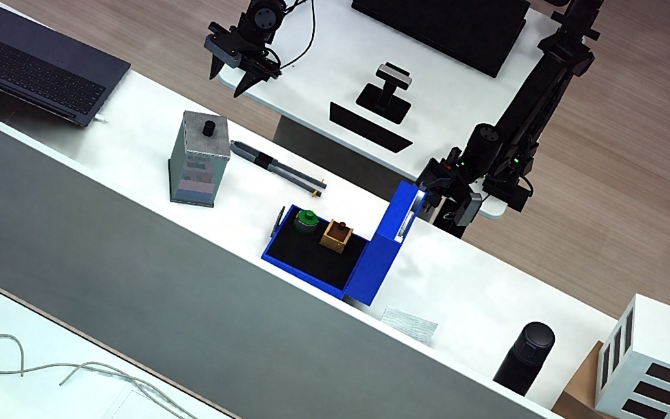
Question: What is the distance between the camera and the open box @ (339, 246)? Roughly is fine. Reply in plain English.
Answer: As far as I can tell, the open box @ (339, 246) is 2.9 metres from the camera.

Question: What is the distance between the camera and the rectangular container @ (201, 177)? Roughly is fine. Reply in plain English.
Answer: As far as I can tell, the rectangular container @ (201, 177) is 2.9 metres from the camera.

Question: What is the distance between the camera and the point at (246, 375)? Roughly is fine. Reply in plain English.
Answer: As far as I can tell, the point at (246, 375) is 2.5 metres from the camera.

